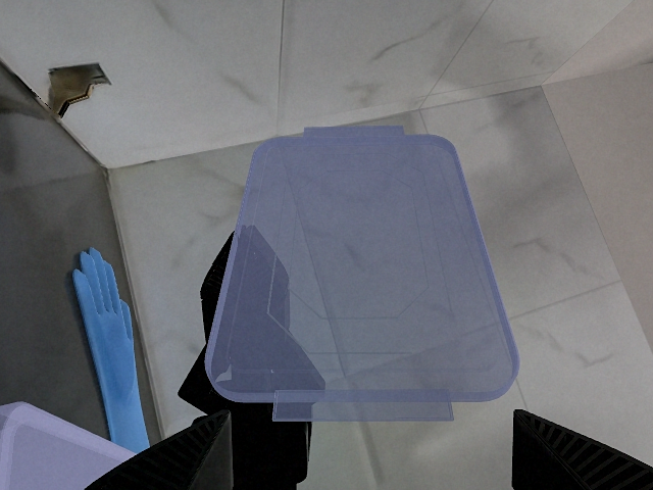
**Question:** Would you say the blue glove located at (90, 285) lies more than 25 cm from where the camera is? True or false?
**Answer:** True.

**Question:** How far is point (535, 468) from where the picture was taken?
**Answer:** Around 11.7 cm.

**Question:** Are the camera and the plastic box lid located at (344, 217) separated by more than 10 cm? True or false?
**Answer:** True.

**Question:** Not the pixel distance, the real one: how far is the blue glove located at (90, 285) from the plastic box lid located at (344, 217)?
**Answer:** Somewhere around 39.4 cm.

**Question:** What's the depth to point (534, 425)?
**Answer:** Its depth is about 12.2 cm.

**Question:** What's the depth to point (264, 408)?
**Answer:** Roughly 27.5 cm.

